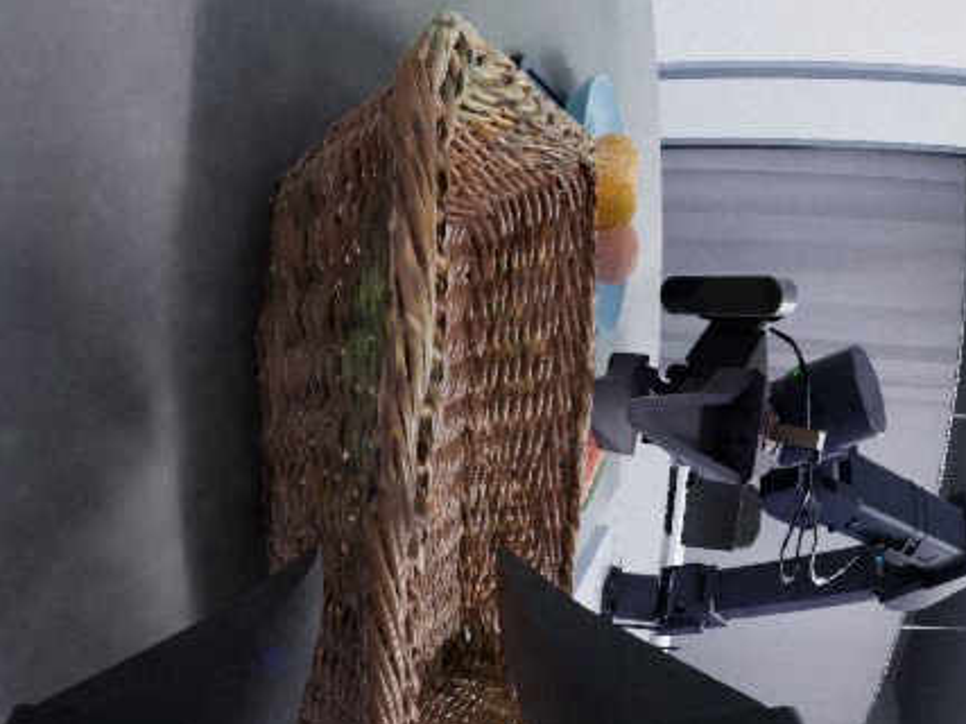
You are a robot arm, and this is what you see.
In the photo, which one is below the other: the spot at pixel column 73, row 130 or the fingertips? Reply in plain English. In the photo, the fingertips are below the spot at pixel column 73, row 130.
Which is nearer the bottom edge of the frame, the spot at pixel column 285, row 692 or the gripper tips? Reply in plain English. The spot at pixel column 285, row 692 is closer to the bottom edge than the gripper tips.
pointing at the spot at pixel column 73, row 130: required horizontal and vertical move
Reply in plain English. Roughly 7.7 centimeters left and 9.8 centimeters up.
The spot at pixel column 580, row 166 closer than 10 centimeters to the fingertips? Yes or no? no
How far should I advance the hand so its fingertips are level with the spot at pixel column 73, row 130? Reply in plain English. I'd say 2.3 centimeters.
